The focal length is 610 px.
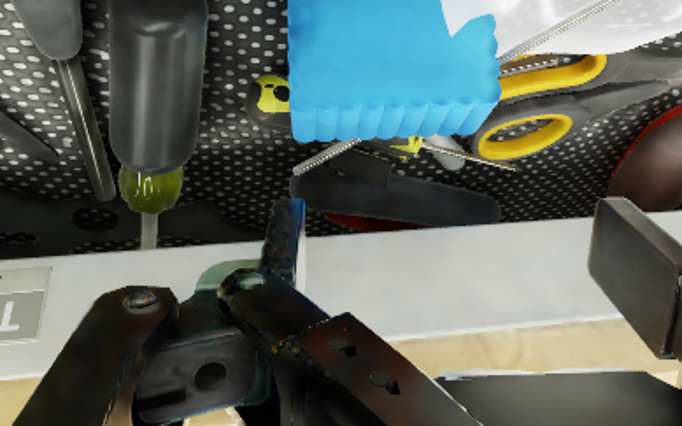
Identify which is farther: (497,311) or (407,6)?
(497,311)

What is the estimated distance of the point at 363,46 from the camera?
17.8 cm

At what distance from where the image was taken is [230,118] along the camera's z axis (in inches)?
9.77

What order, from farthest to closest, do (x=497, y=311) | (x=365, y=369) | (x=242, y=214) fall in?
(x=242, y=214) → (x=497, y=311) → (x=365, y=369)

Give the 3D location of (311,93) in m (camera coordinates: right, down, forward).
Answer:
(-0.009, -0.035, 0.176)

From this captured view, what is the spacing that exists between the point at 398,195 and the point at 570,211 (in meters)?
0.126

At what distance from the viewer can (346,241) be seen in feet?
0.694

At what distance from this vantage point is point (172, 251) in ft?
0.670

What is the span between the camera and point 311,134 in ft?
0.640

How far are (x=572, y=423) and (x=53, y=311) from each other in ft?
0.525

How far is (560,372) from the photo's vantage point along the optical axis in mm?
92

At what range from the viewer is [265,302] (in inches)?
4.03

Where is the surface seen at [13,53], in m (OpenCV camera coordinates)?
(-0.113, -0.055, 0.208)

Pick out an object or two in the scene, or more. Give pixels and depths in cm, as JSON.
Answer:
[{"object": "blue block", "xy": [404, 55], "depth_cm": 17.7}]

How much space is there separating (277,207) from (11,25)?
126mm

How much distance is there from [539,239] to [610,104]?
0.081m

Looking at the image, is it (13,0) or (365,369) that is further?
(13,0)

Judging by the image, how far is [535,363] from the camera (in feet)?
0.637
